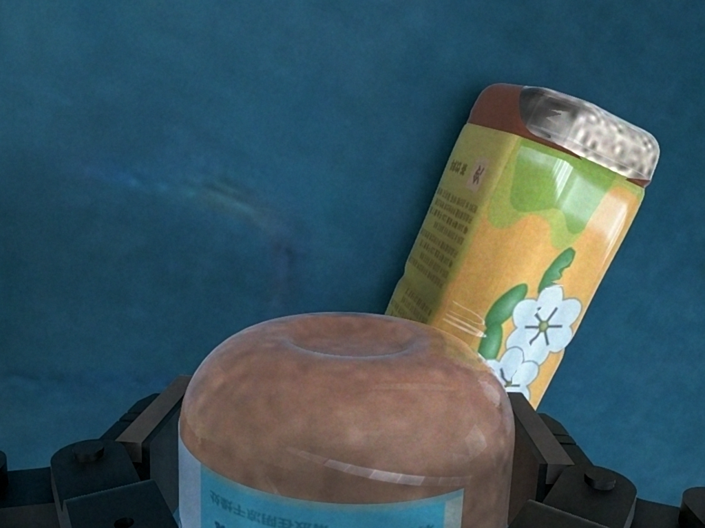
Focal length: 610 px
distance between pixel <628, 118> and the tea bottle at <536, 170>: 10 centimetres.
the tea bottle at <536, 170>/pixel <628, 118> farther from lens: Pixel <628, 118>.
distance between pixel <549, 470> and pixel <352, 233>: 15 centimetres.
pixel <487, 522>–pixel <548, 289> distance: 11 centimetres.
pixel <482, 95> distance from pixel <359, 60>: 5 centimetres.
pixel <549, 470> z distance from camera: 11 centimetres.
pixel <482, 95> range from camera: 22 centimetres.
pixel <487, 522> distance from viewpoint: 11 centimetres.
